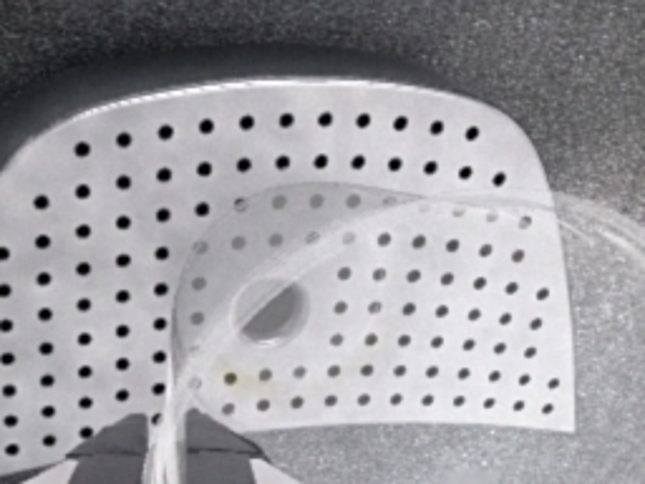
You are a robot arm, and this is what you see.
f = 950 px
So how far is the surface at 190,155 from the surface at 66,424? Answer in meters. 0.073
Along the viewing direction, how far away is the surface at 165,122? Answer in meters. 0.206
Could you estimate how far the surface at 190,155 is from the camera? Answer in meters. 0.211
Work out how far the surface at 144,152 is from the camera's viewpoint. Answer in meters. 0.207
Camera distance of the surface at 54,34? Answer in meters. 0.223
